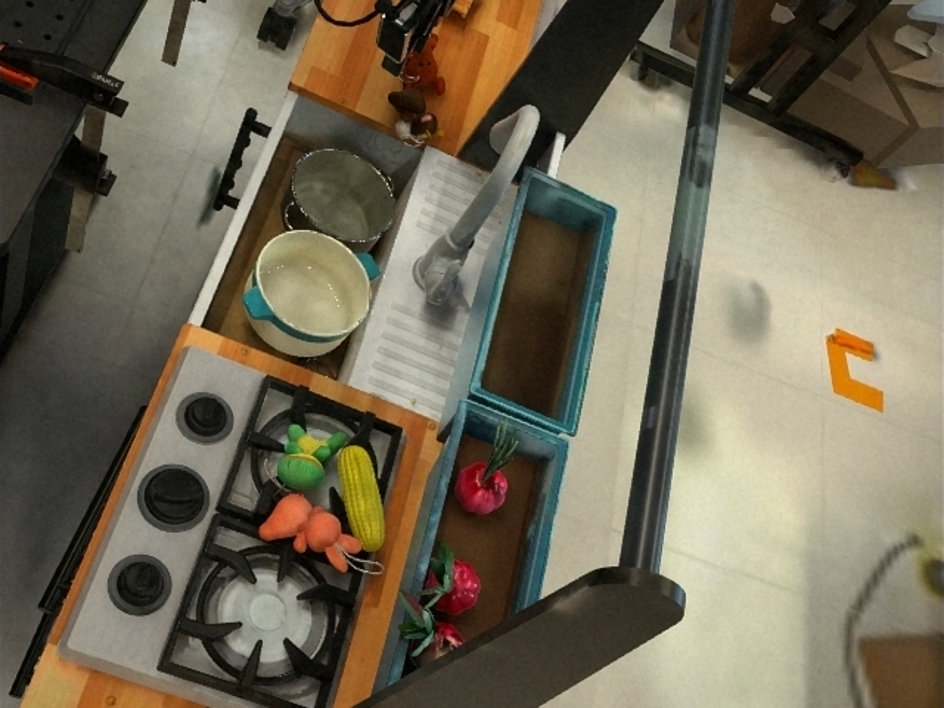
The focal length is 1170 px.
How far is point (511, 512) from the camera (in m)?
0.972
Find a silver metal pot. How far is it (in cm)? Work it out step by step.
Pixel: (351, 183)
Opposite edges: (289, 181), (394, 216)
Size in the image = √((394 − 289)² + (216 − 181)²) = 111 px
Real size ≈ 12.3 cm
Distance = focal length × real size ÷ size in the image = 1170 × 12.3 ÷ 111 = 129.6 cm
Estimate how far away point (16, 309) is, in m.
1.577
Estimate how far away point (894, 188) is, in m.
2.540
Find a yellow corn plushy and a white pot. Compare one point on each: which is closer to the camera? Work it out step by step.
Yellow corn plushy: pixel (372, 537), depth ≈ 100.8 cm
White pot: pixel (316, 288), depth ≈ 127.0 cm
Depths: 100.8 < 127.0
Answer: yellow corn plushy
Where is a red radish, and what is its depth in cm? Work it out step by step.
Pixel: (456, 583)
Opposite edges: (429, 572), (476, 594)
Size in the image = √((476 − 429)² + (594 − 572)²) = 52 px
Real size ≈ 3.9 cm
Distance = focal length × real size ÷ size in the image = 1170 × 3.9 ÷ 52 = 87.8 cm
